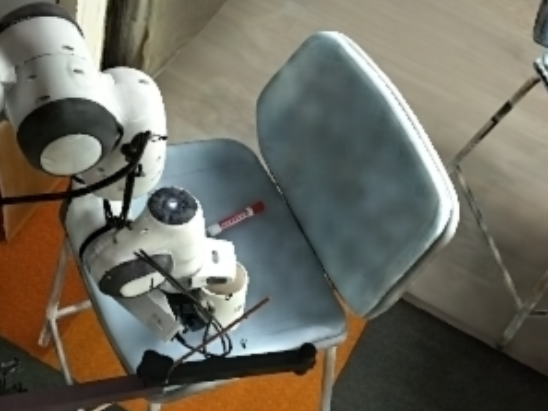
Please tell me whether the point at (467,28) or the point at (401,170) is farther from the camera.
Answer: I'd go with the point at (467,28).
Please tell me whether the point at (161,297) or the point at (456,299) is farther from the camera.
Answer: I'd go with the point at (456,299).
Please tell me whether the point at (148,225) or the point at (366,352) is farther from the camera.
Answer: I'd go with the point at (366,352).
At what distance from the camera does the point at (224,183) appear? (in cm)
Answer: It's about 210 centimeters away.
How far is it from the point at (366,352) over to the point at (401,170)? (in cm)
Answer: Around 89 centimeters.
